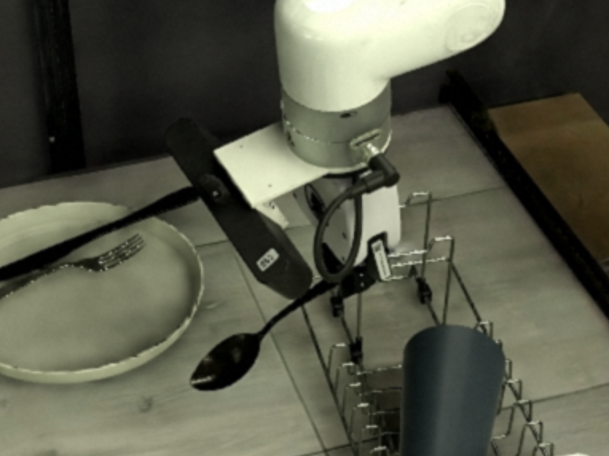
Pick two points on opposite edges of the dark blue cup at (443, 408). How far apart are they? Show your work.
Physical size ≈ 7.9 cm
Opposite edges: (400, 407), (497, 410)
Size in pixels = √((497 − 400)² + (410 − 407)²) = 97 px
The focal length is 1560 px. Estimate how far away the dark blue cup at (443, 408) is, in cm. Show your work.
Distance from the camera = focal length × physical size ÷ size in pixels = 1560 × 7.9 ÷ 97 = 127.1 cm
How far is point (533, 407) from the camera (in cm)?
138.5
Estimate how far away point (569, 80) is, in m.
1.82
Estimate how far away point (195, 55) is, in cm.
168.4
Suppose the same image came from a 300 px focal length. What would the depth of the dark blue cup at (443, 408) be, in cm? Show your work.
Distance from the camera = focal length × physical size ÷ size in pixels = 300 × 7.9 ÷ 97 = 24.4 cm
